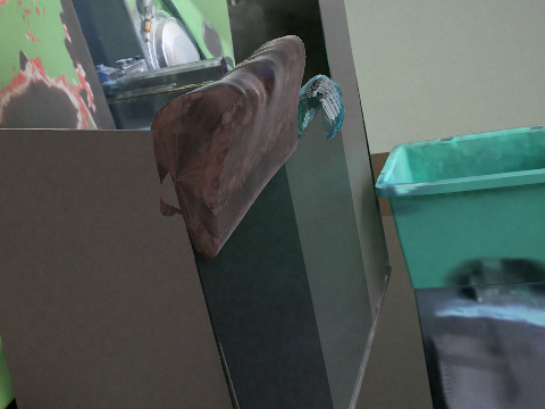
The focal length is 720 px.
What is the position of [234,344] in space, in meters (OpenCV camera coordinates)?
(-0.033, 0.122, 0.626)

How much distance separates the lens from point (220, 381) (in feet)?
2.010

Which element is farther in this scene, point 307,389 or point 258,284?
point 307,389

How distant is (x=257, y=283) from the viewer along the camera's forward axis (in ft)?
2.265

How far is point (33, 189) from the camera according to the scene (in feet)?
1.907

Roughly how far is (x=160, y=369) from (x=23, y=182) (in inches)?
7.78

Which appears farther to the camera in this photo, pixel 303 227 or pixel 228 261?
pixel 303 227

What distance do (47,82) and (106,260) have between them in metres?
0.342

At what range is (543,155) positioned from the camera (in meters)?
1.235

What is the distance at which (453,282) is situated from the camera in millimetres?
1174

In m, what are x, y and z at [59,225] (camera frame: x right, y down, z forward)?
(-0.175, 0.017, 0.590)

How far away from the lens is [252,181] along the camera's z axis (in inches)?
25.28

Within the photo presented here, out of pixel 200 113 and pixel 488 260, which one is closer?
pixel 200 113

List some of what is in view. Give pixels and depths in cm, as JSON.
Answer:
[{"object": "teal plastic bin", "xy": [533, 190], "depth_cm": 107.1}]

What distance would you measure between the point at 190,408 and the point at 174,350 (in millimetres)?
62

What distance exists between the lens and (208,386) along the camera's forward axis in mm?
619

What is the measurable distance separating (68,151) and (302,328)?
1.218ft

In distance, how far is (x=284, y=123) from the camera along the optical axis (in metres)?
0.735
